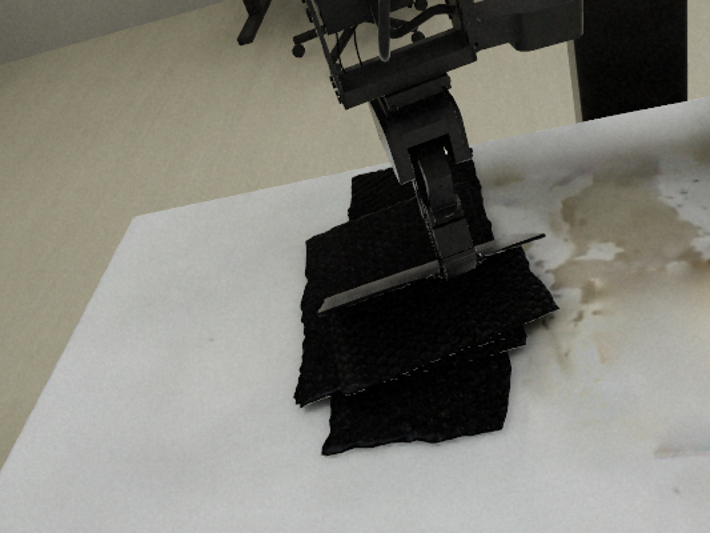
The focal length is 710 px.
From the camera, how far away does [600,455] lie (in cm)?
53.8

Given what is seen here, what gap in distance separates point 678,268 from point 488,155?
30.2 cm

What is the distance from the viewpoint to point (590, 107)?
3.393 feet

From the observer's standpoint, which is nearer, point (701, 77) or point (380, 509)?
point (380, 509)

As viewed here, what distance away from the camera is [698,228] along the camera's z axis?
683mm

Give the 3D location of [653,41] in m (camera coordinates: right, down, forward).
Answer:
(0.406, -0.305, 0.960)

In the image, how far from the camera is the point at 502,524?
1.707ft

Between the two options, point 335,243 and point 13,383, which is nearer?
point 335,243

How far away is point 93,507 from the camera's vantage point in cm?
65.2

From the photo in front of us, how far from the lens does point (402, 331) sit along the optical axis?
2.220 feet

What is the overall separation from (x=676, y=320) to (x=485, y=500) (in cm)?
23.2

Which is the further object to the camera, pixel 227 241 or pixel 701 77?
pixel 701 77

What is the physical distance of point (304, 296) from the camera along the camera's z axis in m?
0.775

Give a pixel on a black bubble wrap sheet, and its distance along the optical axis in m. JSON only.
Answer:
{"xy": [509, 293], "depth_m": 0.674}

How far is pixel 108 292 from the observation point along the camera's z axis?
35.82 inches

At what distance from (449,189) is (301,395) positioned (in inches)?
10.19

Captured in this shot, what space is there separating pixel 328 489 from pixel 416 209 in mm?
356

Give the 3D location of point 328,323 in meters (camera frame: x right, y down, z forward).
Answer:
(-0.027, 0.058, 0.726)
